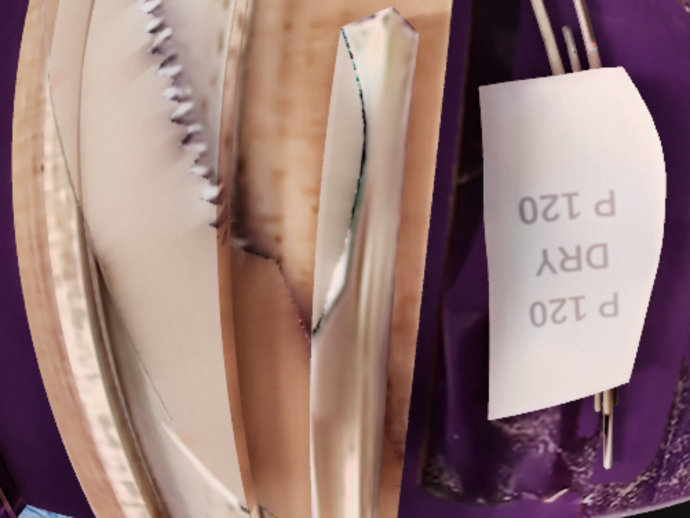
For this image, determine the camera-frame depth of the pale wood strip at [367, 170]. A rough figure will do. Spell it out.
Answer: four inches
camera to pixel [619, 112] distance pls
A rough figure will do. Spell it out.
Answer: four inches
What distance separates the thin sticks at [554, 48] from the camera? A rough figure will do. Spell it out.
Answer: four inches
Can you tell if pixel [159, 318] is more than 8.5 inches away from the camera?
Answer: no
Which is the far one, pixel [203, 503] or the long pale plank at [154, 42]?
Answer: pixel [203, 503]
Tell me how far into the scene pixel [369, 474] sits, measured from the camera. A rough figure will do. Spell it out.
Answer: five inches
